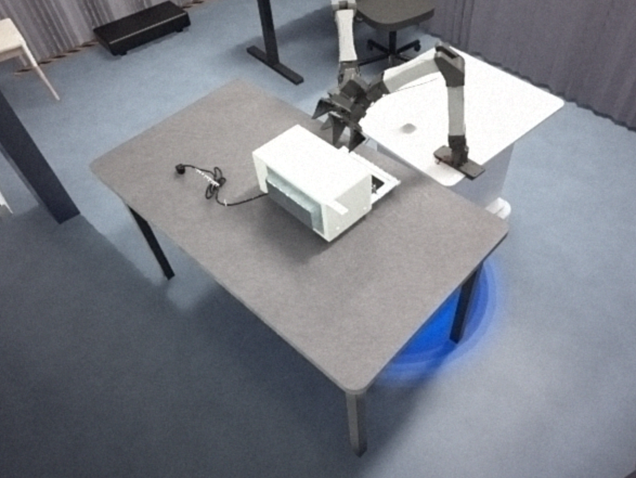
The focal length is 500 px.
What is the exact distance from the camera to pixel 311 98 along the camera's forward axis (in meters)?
3.522

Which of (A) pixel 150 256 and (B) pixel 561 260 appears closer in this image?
(B) pixel 561 260

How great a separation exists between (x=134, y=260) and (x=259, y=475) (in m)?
1.328

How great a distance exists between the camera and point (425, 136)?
1.979 m

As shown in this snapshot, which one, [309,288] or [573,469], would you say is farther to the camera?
[573,469]

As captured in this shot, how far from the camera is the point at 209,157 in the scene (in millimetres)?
2000

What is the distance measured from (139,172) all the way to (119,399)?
38.81 inches

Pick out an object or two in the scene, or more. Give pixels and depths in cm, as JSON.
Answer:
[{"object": "black power cord", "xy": [181, 167], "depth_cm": 190.8}, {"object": "white toaster oven", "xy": [323, 204], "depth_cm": 150.8}]

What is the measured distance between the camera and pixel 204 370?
224.3 cm

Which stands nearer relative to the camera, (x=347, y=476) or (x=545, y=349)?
(x=347, y=476)

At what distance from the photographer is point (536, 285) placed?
7.782ft

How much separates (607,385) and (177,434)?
1.793m

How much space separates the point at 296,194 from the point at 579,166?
206.5 centimetres

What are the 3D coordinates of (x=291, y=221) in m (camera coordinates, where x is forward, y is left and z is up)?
(1.742, 0.089, 0.061)

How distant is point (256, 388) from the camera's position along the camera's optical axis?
2.164 metres

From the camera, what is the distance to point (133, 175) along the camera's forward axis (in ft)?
6.461

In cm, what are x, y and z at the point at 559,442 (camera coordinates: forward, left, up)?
(190.2, -94.3, -79.3)

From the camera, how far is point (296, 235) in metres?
1.698
